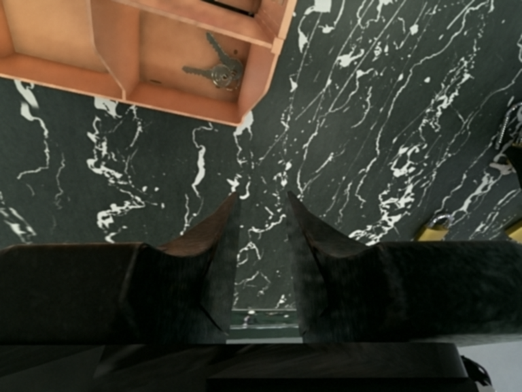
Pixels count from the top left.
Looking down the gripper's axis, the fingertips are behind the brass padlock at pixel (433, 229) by 7.8 cm.
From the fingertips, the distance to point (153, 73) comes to 13.9 cm.
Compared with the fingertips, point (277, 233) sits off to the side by 2.2 cm to the right.
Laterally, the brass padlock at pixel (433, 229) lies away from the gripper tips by 24.0 cm to the right.
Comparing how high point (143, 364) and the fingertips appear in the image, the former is lower.
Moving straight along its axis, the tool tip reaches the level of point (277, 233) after 6.8 cm.
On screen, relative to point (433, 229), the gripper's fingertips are higher.
